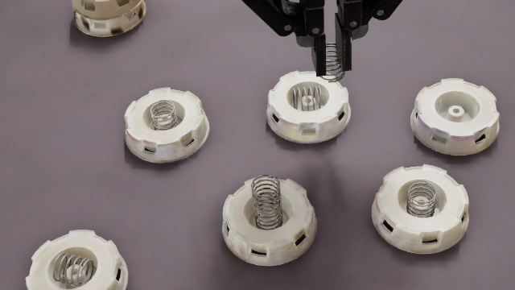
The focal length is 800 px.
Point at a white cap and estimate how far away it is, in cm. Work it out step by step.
Location: (411, 233)
Opposite edges: (371, 209), (468, 209)
Size in the image = 468 - 371 = 97 px
Real size ≈ 6.4 cm
Distance from the camera = focal length × real size / size in the image = 800 × 6.4 / 97 = 52.8 cm
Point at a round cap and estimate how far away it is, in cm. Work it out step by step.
Location: (116, 29)
Opposite edges: (74, 22), (143, 17)
Size in the image = √((143 - 74)² + (22 - 17)²) = 69 px
Real size ≈ 6.2 cm
Distance from the camera = focal length × real size / size in the image = 800 × 6.2 / 69 = 71.9 cm
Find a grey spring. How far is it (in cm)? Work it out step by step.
Location: (280, 213)
Opposite edges: (255, 221), (282, 216)
Size in the image = √((282 - 255)² + (221 - 216)²) = 27 px
Real size ≈ 1.9 cm
Distance from the camera = focal length × real size / size in the image = 800 × 1.9 / 27 = 56.3 cm
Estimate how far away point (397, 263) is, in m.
0.525
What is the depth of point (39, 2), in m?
0.746
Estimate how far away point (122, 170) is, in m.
0.597
